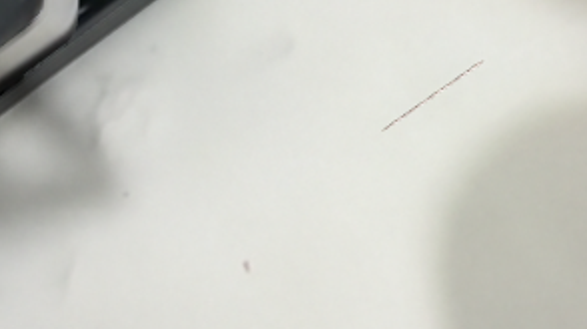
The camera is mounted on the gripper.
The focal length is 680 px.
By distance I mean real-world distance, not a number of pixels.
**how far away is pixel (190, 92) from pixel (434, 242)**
about 8 cm

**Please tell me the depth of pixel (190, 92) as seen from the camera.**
about 20 cm

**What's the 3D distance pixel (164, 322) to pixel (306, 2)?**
about 10 cm

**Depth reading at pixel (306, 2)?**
about 20 cm

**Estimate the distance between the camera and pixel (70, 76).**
about 20 cm

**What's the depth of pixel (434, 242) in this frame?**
about 19 cm

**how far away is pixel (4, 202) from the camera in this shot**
about 20 cm

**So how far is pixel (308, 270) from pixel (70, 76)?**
about 9 cm

